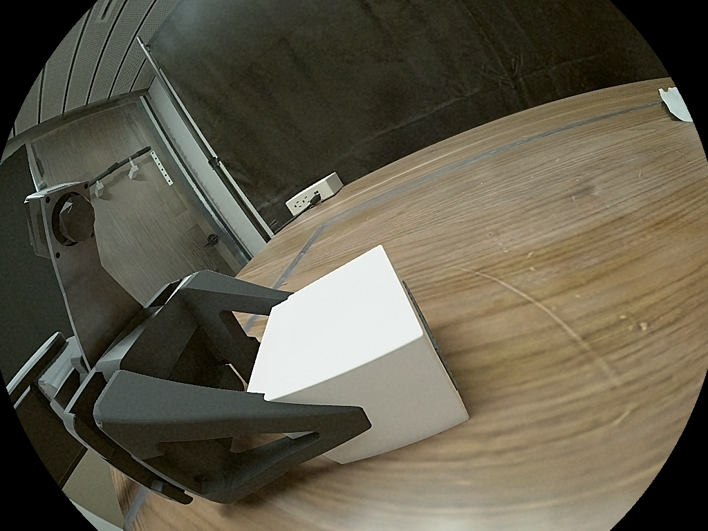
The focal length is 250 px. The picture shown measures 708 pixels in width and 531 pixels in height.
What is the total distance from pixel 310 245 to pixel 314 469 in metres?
0.292

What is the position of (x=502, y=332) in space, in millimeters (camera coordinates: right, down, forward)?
(61, 28, 91)

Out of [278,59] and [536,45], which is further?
[278,59]

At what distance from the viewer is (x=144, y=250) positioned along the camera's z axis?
1.208 m

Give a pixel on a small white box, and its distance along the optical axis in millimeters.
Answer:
(306,339), 69 millimeters

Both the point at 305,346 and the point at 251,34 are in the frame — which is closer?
the point at 305,346

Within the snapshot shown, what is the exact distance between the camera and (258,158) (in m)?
0.643

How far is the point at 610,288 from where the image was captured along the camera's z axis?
0.067 m

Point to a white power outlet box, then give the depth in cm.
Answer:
(314,192), 59.7 cm

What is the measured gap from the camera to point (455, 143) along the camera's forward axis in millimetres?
419

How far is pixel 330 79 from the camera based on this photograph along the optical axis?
1.562 feet

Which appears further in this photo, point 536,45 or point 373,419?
point 536,45

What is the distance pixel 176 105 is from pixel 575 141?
0.917 metres

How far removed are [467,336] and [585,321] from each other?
2.05 inches

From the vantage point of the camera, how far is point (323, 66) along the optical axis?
45.8cm

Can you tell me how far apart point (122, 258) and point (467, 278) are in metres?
1.715

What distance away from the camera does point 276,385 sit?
0.191 feet

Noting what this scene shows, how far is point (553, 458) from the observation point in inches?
1.64

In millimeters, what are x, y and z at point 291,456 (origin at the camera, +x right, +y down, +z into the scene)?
(-20, 60, 62)
